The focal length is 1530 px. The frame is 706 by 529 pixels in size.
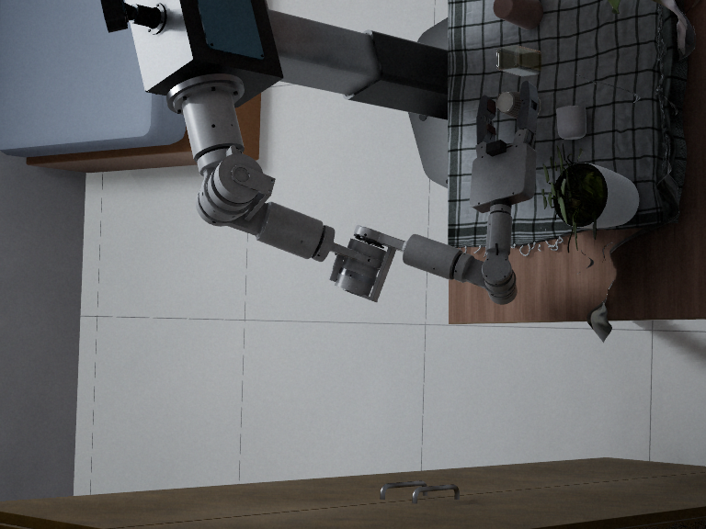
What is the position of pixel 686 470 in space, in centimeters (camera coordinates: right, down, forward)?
(83.5, 51.7, 382.0)

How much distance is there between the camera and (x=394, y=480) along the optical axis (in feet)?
10.88

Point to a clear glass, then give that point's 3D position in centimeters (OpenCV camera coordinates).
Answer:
(524, 65), at (39.5, -45.8, 351.3)

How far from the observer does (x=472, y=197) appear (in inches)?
135.60

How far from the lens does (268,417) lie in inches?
202.42

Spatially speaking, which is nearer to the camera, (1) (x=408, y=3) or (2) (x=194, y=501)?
(2) (x=194, y=501)

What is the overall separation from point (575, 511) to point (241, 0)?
55.90 inches

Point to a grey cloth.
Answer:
[665,188]

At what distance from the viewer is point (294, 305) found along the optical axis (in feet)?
16.70

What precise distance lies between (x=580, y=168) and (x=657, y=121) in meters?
0.20

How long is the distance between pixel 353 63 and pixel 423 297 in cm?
114.8

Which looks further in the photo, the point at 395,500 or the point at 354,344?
the point at 354,344

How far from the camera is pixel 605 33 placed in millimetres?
3453

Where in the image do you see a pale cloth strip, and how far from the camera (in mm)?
(685, 31), 3248 mm

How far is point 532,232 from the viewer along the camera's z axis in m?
3.55

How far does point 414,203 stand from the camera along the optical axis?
476.9cm

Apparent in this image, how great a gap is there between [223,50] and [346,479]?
982 millimetres

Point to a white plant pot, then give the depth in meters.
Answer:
(576, 201), 3.306 meters

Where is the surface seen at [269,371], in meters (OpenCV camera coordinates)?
(-0.281, 0.362, 5.150)

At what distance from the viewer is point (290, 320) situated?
5.10m

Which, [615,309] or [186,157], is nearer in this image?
[615,309]
